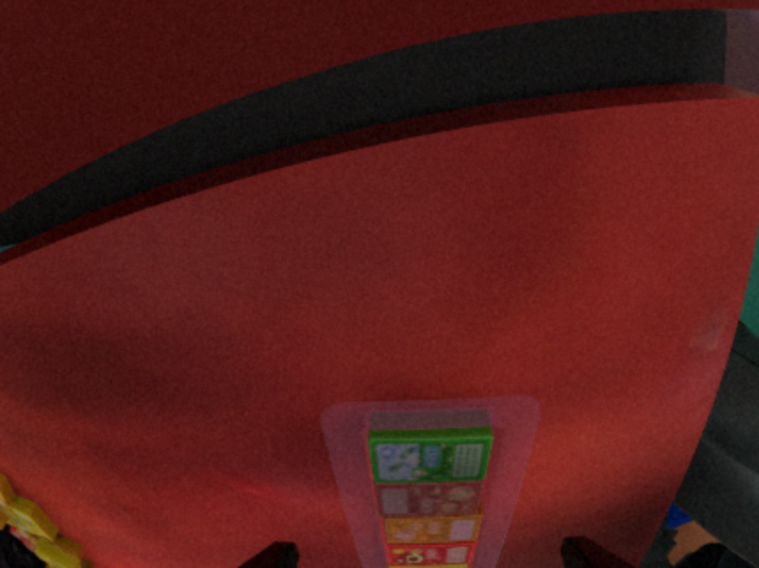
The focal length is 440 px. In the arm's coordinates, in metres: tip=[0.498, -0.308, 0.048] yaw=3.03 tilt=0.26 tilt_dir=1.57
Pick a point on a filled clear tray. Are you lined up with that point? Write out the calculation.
Filled clear tray: pixel (423, 462)
Spot straight below the gripper: (424, 493)
Offset right in the picture ≈ 0.000 m
Offset up in the picture ≈ 0.013 m
Picture right, in the arm's axes = (cos(yaw), sin(yaw)) = (cos(3.03), sin(3.03)) = (-0.994, 0.111)
Picture up, in the arm's axes = (-sin(yaw), cos(yaw)) = (-0.111, -0.994)
Move = offset right * picture right + offset up * picture up = 0.000 * (-0.994, 0.111) + 0.013 * (-0.111, -0.994) = (-0.001, -0.013) m
New position = tip + move = (0.498, -0.308) + (-0.001, -0.013) = (0.497, -0.321) m
Distance to move = sqrt((-0.001)^2 + (-0.013)^2) = 0.013 m
Lined up (within 0.02 m)? 0.013 < 0.02, so yes
